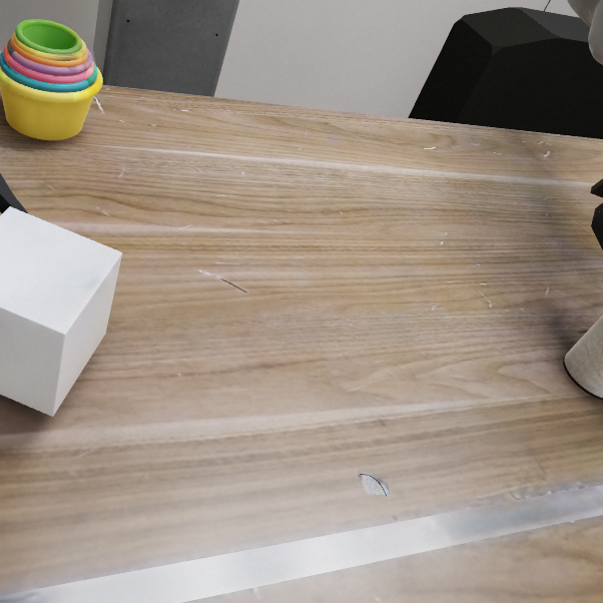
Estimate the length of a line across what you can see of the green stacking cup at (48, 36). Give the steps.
Actual size ≈ 5.1 cm
Edge pixels: (15, 30), (81, 43)
Size in pixels = √((81 − 15)² + (43 − 30)²) = 67 px
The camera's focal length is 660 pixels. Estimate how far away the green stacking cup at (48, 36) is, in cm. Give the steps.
Depth = focal length × actual size / size in pixels = 660 × 5.1 / 67 = 50.2 cm
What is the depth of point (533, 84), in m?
1.75
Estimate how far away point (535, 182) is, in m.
0.72
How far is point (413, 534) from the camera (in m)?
0.36
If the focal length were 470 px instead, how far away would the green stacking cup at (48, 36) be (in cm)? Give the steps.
Depth = focal length × actual size / size in pixels = 470 × 5.1 / 67 = 35.8 cm
